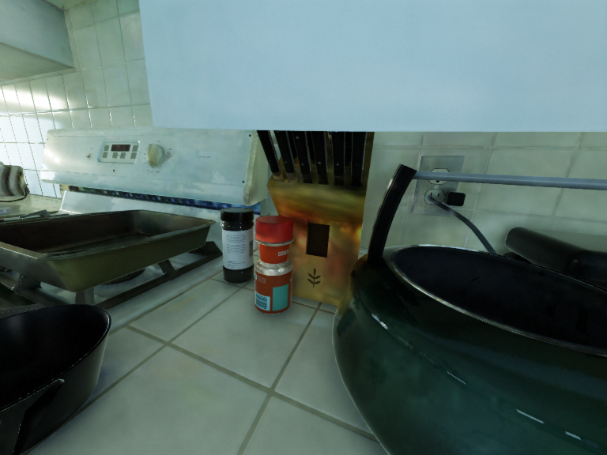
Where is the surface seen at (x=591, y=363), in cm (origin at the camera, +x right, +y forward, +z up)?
(11.3, 8.1, -5.3)

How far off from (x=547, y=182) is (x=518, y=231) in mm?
307

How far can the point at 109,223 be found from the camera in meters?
0.390

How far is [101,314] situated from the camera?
16.5 cm

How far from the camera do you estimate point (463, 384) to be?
84mm

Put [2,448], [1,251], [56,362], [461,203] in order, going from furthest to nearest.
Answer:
[461,203]
[1,251]
[56,362]
[2,448]

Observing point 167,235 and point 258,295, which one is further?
point 167,235

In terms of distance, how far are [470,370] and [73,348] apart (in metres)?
0.272

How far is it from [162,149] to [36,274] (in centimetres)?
33.1

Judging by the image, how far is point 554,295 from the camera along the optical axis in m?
0.184

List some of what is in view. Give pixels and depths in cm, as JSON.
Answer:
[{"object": "power cord", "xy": [462, 219], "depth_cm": 35.5}, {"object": "spice jar", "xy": [272, 269], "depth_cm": 22.6}, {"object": "kitchen knife", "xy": [277, 170], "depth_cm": 20.5}, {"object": "dark baking pan", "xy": [131, 248], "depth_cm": 25.1}]

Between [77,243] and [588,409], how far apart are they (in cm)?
54.9

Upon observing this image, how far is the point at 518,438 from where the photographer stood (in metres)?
0.075

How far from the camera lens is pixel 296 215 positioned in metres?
0.251

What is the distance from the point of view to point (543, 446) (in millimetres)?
72

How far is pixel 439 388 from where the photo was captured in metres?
0.091

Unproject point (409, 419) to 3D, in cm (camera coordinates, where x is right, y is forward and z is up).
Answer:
(5.1, 9.9, -9.1)

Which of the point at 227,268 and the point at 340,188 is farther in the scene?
the point at 227,268
